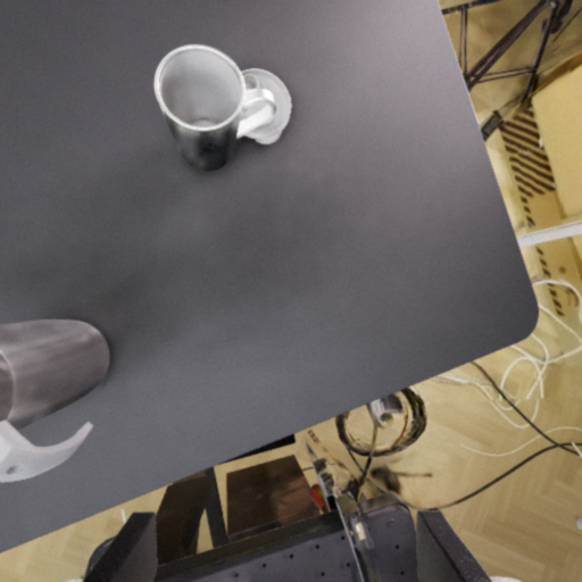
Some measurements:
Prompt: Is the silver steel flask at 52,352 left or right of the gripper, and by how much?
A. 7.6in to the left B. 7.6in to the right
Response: A

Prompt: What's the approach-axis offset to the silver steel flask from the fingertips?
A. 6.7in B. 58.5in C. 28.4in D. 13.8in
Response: A

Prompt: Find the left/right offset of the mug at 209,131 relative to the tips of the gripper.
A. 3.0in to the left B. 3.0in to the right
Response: A

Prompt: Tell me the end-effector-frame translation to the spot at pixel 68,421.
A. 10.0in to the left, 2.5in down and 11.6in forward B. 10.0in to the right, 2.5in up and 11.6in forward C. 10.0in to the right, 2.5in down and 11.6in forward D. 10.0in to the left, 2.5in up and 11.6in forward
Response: A

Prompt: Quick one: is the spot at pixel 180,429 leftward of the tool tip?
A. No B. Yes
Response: B

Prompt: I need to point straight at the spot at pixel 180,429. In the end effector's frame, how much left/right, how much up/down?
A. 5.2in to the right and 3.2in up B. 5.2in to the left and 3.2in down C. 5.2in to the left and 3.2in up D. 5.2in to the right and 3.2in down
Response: B

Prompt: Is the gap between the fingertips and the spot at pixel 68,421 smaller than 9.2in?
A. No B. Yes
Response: A

